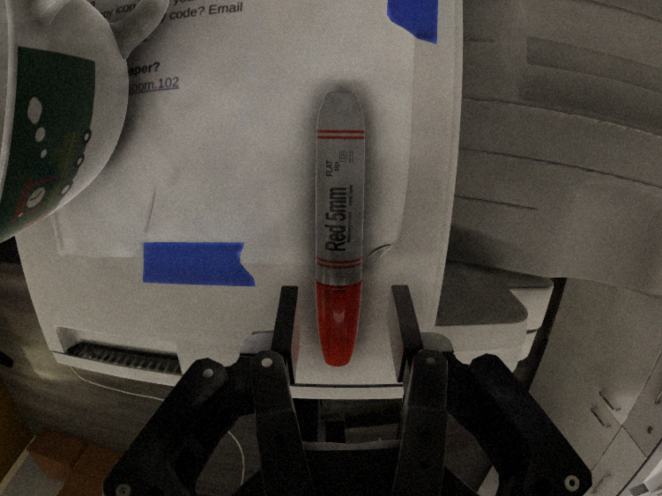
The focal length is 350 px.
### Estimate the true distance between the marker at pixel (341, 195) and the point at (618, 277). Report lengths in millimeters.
248

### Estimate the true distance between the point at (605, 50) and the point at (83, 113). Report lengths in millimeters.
318

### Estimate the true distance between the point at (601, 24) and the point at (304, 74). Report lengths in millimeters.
228

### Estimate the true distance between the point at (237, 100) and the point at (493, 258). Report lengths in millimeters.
213

